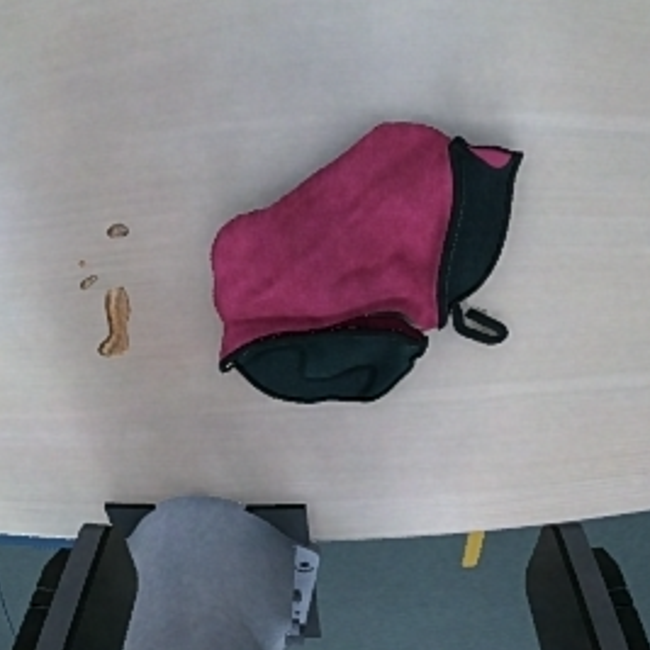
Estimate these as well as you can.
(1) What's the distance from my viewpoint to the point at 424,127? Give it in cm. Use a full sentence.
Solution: From the viewpoint of this photo, the point at 424,127 is 28.9 centimeters away.
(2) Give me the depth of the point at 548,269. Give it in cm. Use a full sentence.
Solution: The distance between the lens and the point at 548,269 is 33.6 centimeters.
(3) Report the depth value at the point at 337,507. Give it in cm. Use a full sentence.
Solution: The camera is separated from the point at 337,507 by 43.7 centimeters.
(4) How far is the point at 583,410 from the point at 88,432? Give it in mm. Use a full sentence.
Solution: From the point at 583,410 to the point at 88,432 it is 370 millimeters.
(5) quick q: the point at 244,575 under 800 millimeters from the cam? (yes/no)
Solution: yes
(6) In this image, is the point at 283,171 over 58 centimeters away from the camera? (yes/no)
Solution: no
